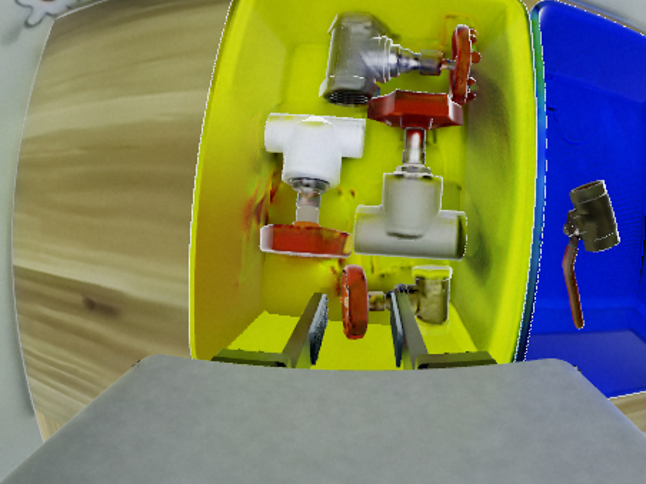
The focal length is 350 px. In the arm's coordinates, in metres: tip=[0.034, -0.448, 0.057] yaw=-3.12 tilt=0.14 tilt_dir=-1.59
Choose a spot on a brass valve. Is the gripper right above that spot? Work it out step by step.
Brass valve: at (436, 299)
Going straight down, the gripper lands at: (359, 302)
Offset right in the picture ≈ 0.050 m
Offset up in the picture ≈ 0.002 m
Picture right, in the arm's axes = (cos(yaw), sin(yaw)) = (cos(-3.12), sin(-3.12)) = (-1.000, -0.022)
Picture up, in the arm's axes = (-sin(yaw), cos(yaw)) = (0.022, -1.000)
Move = offset right × picture right + offset up × picture up = 0.050 × (-1.000, -0.022) + 0.002 × (0.022, -1.000) = (-0.050, -0.003) m
New position = tip + move = (0.034, -0.448) + (-0.050, -0.003) = (-0.016, -0.451) m
Distance to move = √((-0.050)² + (-0.003)²) = 0.050 m
Lined up (within 0.02 m)? 0.050 ≥ 0.02, so no
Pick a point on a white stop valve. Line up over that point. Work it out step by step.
White stop valve: at (307, 147)
Going straight down, the gripper lands at: (359, 302)
Offset right in the picture ≈ -0.031 m
Offset up in the picture ≈ 0.098 m
Picture right, in the arm's axes = (cos(yaw), sin(yaw)) = (cos(-3.12), sin(-3.12)) = (-1.000, -0.022)
Picture up, in the arm's axes = (-sin(yaw), cos(yaw)) = (0.022, -1.000)
Move = offset right × picture right + offset up × picture up = -0.031 × (-1.000, -0.022) + 0.098 × (0.022, -1.000) = (0.033, -0.097) m
New position = tip + move = (0.034, -0.448) + (0.033, -0.097) = (0.067, -0.545) m
Distance to move = √(0.033² + (-0.097)²) = 0.102 m
Already lined up (within 0.02 m)? 0.102 ≥ 0.02, so no
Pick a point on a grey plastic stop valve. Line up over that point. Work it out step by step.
Grey plastic stop valve: at (416, 189)
Going straight down, the gripper lands at: (359, 302)
Offset right in the picture ≈ 0.035 m
Offset up in the picture ≈ 0.071 m
Picture right, in the arm's axes = (cos(yaw), sin(yaw)) = (cos(-3.12), sin(-3.12)) = (-1.000, -0.022)
Picture up, in the arm's axes = (-sin(yaw), cos(yaw)) = (0.022, -1.000)
Move = offset right × picture right + offset up × picture up = 0.035 × (-1.000, -0.022) + 0.071 × (0.022, -1.000) = (-0.033, -0.072) m
New position = tip + move = (0.034, -0.448) + (-0.033, -0.072) = (0.001, -0.520) m
Distance to move = √((-0.033)² + (-0.072)²) = 0.079 m
Already lined up (within 0.02 m)? 0.079 ≥ 0.02, so no
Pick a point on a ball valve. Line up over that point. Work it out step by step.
Ball valve: at (599, 226)
Going straight down, the gripper lands at: (359, 302)
Offset right in the picture ≈ 0.177 m
Offset up in the picture ≈ 0.049 m
Picture right, in the arm's axes = (cos(yaw), sin(yaw)) = (cos(-3.12), sin(-3.12)) = (-1.000, -0.022)
Picture up, in the arm's axes = (-sin(yaw), cos(yaw)) = (0.022, -1.000)
Move = offset right × picture right + offset up × picture up = 0.177 × (-1.000, -0.022) + 0.049 × (0.022, -1.000) = (-0.176, -0.053) m
New position = tip + move = (0.034, -0.448) + (-0.176, -0.053) = (-0.142, -0.501) m
Distance to move = √((-0.176)² + (-0.053)²) = 0.184 m
Already lined up (within 0.02 m)? 0.184 ≥ 0.02, so no
